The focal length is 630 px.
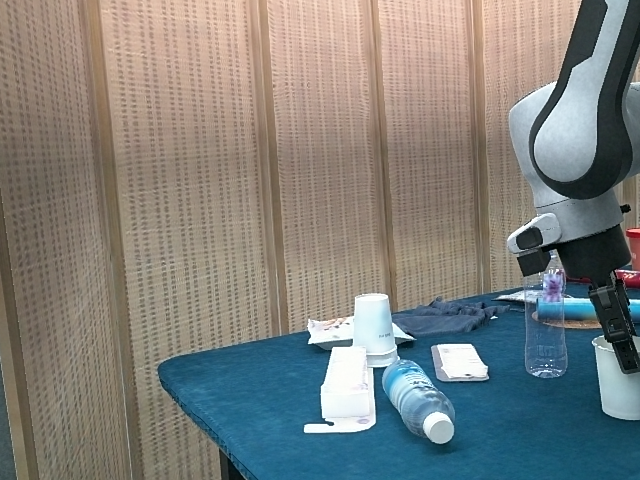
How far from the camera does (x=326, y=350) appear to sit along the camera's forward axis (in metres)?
1.086

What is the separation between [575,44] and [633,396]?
410mm

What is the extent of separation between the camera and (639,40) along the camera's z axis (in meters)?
0.563

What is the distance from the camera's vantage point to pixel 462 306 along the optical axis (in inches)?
47.85

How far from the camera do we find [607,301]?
2.289 ft

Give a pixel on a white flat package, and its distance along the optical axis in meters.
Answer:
(448, 366), 0.947 meters

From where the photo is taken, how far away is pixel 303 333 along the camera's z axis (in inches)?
47.40

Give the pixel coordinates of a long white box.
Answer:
(348,375)

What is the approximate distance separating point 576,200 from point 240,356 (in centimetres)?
61.1

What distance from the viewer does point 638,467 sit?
63.4 cm

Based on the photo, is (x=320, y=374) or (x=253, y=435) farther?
(x=320, y=374)

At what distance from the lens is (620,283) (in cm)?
74.0

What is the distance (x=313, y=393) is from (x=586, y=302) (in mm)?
564

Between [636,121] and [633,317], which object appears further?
[633,317]

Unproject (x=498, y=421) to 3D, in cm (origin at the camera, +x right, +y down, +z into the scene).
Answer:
(21.4, 21.8, 76.0)

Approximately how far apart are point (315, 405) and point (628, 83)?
0.532 meters

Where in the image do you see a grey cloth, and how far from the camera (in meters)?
(419,323), 1.170 meters

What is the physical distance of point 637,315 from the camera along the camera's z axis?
1.116 metres

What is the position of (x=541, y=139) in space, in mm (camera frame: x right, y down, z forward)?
(219, -99, 628)

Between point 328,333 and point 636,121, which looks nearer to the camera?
point 636,121
